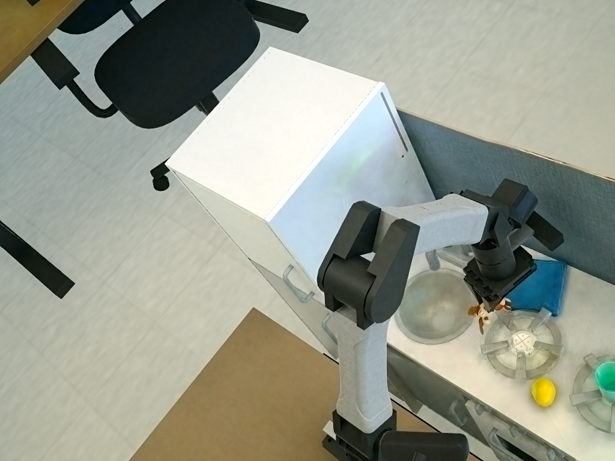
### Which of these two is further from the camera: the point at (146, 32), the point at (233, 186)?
The point at (146, 32) is further.

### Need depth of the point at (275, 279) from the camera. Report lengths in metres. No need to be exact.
1.6 m from the camera.

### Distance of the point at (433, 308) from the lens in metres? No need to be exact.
It's about 1.5 m away.

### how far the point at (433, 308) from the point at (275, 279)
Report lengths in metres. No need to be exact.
Looks like 0.3 m.

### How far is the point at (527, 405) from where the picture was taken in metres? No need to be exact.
About 1.2 m from the camera.

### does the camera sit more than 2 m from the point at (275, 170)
no

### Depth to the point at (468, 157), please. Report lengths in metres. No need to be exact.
Close to 1.3 m.

